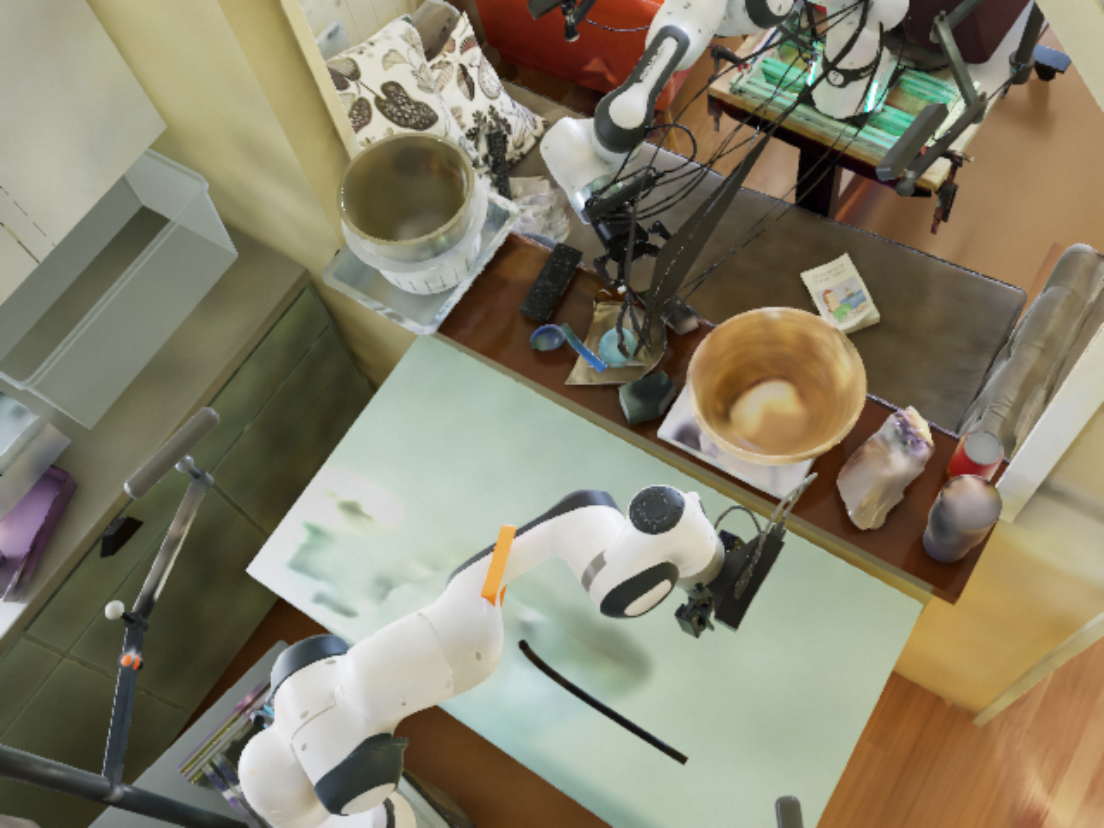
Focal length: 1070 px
how wide is the metallic bowl located at [390, 194], more than 50 centimetres?
Answer: no
Is the wooden bowl located at [790, 404] small enough across to fit a 20 centimetres opening?
Answer: no
Which is more close to camera, the book located at [823, 283] or the metallic bowl located at [390, 194]?
Answer: The closer one is the metallic bowl.
If I'm looking through this camera, how far away is the wooden bowl located at [790, 404] in centimeters?
Answer: Roughly 182 centimetres from the viewpoint.
